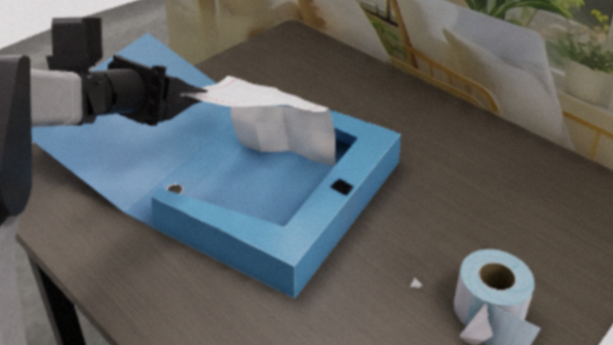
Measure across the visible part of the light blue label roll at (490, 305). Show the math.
Real size ≈ 9.3 cm
Edge pixels: (454, 309), (530, 301)
Size in the image = sqrt((530 - 454)^2 + (309 - 301)^2) = 76 px
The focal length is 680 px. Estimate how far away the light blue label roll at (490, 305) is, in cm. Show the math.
Depth = focal length * real size / size in the image = 680 * 9.3 / 76 = 83.2 cm
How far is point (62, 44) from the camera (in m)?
0.783
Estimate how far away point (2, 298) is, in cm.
53.2
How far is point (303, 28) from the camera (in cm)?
145.1
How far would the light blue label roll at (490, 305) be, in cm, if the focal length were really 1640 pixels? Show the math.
Depth = focal length * real size / size in the image = 1640 * 9.3 / 76 = 200.7 cm
